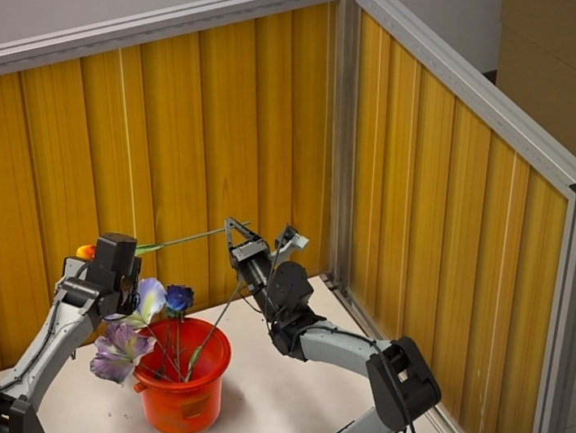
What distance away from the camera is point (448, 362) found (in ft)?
8.69

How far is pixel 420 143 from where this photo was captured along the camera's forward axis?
2.51 metres

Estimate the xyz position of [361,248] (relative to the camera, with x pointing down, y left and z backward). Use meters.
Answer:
(0.069, -0.160, -2.901)

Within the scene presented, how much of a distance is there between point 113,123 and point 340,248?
2.156 ft

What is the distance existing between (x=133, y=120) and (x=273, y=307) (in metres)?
0.49

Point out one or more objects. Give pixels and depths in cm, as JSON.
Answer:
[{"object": "blue rose", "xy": [177, 301], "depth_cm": 257.5}, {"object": "purple iris", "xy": [108, 360], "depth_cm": 246.8}]

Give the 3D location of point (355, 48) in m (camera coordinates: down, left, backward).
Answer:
(-0.333, -0.135, -2.642)

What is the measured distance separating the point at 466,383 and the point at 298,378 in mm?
343

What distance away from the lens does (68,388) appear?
8.792 feet

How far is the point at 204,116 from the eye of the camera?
2613mm

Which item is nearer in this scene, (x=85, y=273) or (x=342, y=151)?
(x=85, y=273)

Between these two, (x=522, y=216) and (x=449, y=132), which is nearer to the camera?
(x=522, y=216)

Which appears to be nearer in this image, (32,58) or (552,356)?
(552,356)

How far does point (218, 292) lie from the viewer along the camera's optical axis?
2.89 metres

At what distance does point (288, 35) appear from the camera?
102.22 inches

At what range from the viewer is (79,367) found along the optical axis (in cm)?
272.9

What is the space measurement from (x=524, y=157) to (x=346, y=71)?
24.22 inches

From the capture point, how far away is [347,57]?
2.65m
